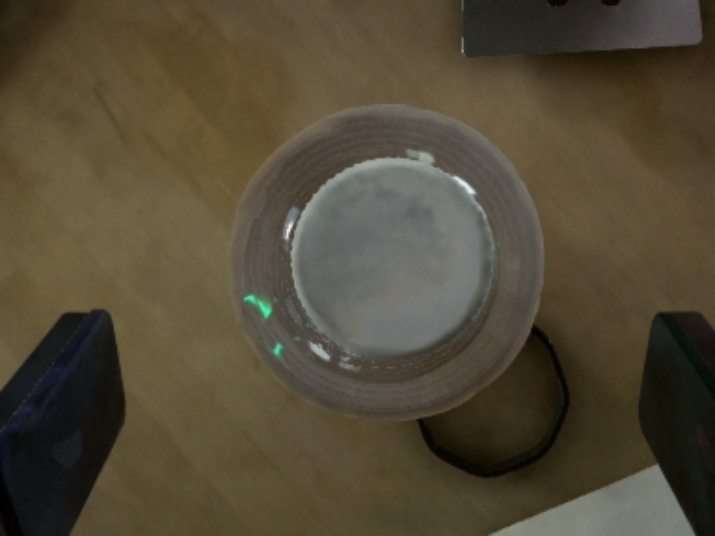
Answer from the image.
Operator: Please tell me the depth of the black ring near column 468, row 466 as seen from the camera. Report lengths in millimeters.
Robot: Around 290 millimeters.
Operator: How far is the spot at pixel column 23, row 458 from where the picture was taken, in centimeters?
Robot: Around 9.4 centimeters.
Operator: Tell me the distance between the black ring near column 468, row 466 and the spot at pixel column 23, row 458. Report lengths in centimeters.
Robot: Around 21.8 centimeters.
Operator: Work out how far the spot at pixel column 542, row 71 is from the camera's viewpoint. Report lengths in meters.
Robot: Around 0.301 meters.
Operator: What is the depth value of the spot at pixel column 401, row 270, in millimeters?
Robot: Around 105 millimeters.
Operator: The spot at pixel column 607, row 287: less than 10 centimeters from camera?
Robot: No.
